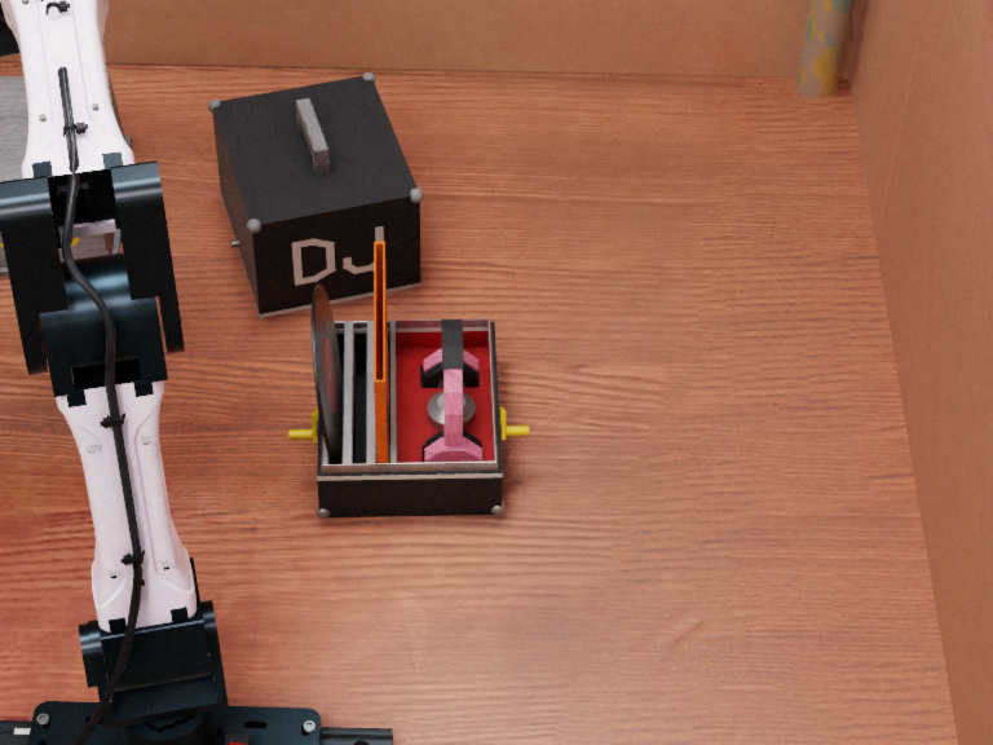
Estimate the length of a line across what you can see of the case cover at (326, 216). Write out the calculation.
True size ≈ 19.1 cm
Endpoints: (302, 86), (342, 302)
Apparent size = sqrt((342 - 302)^2 + (302 - 86)^2) = 220 px
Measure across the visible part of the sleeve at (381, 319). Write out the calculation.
True size ≈ 17.3 cm
Endpoints: (381, 242), (381, 462)
Apparent size = 462 - 242 = 220 px
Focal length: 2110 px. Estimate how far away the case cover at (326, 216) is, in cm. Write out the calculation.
Distance from the camera = focal length * true size / apparent size = 2110 * 19.1 / 220 = 183.2 cm
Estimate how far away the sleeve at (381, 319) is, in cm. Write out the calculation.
Distance from the camera = focal length * true size / apparent size = 2110 * 17.3 / 220 = 165.9 cm
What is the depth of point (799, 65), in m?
1.97
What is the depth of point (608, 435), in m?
1.69
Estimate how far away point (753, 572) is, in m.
1.59
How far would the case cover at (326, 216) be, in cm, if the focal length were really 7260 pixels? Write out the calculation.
Distance from the camera = focal length * true size / apparent size = 7260 * 19.1 / 220 = 630.3 cm
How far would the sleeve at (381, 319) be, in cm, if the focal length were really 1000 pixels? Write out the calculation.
Distance from the camera = focal length * true size / apparent size = 1000 * 17.3 / 220 = 78.6 cm
